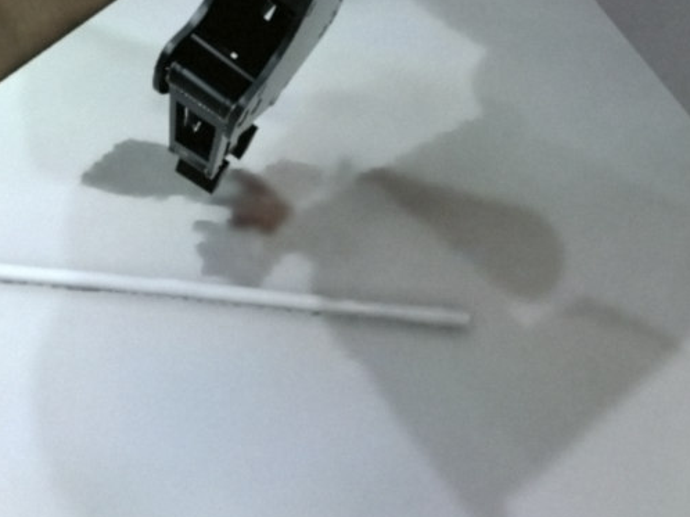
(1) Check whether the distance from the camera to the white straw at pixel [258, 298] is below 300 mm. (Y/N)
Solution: Y
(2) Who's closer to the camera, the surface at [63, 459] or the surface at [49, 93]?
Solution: the surface at [63, 459]
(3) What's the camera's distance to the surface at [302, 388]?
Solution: 156 mm
